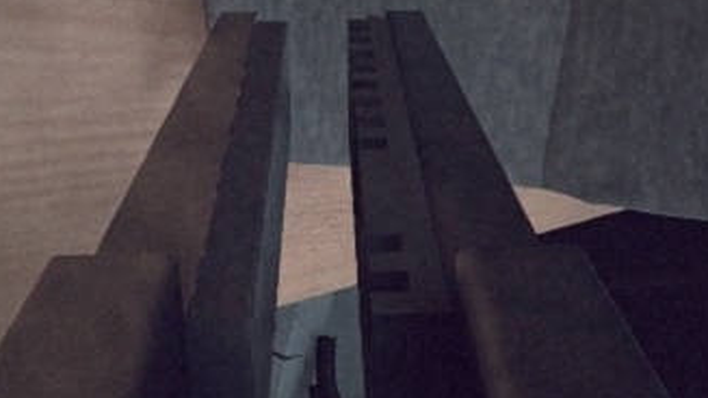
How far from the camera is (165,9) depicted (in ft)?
0.498

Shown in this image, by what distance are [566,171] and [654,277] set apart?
66.3 cm

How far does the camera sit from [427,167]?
6.2cm

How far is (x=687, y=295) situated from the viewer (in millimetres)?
1498

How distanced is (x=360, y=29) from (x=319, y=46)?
0.052 meters

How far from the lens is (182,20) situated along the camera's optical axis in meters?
0.155

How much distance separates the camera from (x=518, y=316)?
0.039m

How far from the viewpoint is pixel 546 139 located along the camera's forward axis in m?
0.135

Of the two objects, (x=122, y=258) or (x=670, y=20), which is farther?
(x=670, y=20)

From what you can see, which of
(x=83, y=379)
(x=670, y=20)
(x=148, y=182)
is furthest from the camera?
(x=670, y=20)

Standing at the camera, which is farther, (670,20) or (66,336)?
(670,20)

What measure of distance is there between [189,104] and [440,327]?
3.3cm

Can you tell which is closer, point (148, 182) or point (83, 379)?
point (83, 379)

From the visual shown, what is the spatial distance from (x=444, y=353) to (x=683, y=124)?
0.282ft

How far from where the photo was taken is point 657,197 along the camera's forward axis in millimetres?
127

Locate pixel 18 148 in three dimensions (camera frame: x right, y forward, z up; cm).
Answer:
(-4.7, 13.8, 0.7)

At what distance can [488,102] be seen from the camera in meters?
0.137

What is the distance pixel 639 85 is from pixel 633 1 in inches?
0.43

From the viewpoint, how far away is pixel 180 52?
6.18 inches

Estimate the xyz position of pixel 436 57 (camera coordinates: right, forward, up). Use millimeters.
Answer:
(7, 82, 12)

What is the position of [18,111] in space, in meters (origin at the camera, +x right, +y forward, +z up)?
(-0.047, 0.136, 0.012)

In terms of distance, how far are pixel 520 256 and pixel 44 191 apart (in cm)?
11.3

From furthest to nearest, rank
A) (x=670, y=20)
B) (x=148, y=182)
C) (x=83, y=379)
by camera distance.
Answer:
1. (x=670, y=20)
2. (x=148, y=182)
3. (x=83, y=379)
